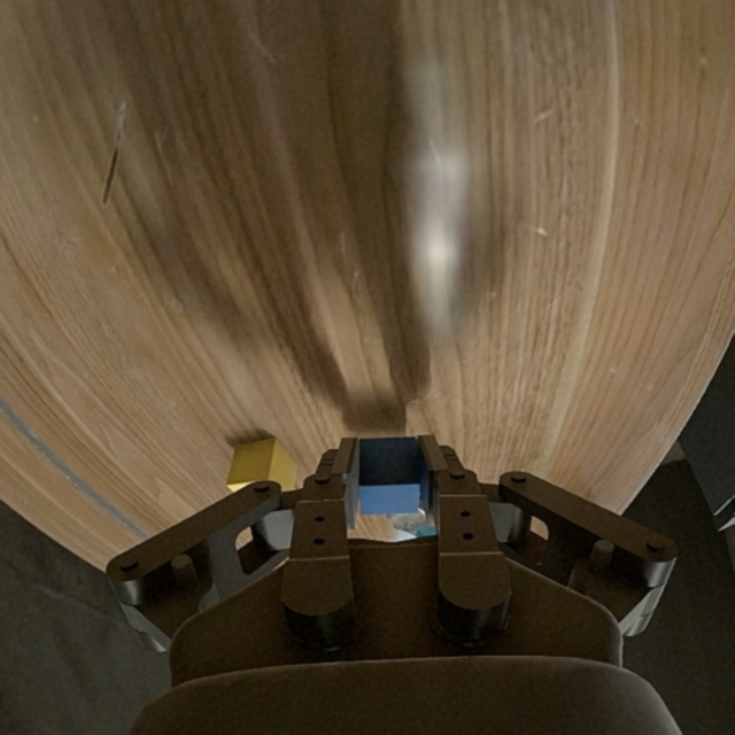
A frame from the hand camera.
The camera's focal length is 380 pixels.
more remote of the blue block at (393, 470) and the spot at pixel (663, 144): blue block at (393, 470)
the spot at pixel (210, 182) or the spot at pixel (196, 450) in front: spot at pixel (210, 182)
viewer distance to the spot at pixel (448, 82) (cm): 8.5
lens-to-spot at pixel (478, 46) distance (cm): 7.7
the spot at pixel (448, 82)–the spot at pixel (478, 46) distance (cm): 1.5
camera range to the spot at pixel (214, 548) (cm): 8.3
